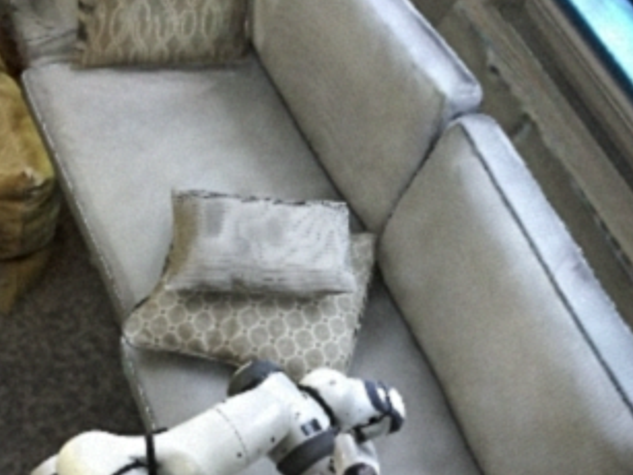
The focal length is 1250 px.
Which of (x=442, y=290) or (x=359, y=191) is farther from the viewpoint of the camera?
(x=359, y=191)

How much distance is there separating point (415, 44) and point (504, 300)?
67.1 cm

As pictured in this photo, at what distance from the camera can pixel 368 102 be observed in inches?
118.31

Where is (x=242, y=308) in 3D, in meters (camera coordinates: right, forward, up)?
(-0.164, 2.783, -0.158)

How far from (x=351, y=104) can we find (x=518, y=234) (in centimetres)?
62.7

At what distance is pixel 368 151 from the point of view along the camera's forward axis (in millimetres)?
3033

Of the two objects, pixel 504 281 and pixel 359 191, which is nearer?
pixel 504 281

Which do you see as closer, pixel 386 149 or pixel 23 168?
pixel 386 149

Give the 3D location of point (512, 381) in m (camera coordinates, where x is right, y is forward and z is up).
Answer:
(0.413, 2.604, -0.302)

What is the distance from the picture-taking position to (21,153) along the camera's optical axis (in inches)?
128.29

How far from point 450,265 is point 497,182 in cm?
21.6

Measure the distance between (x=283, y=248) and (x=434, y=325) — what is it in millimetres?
393

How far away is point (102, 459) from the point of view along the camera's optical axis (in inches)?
73.84

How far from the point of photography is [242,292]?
9.051ft

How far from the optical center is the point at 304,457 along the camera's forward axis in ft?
6.647

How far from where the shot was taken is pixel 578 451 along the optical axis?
246.7 cm

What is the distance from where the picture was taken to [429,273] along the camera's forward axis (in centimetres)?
282.6
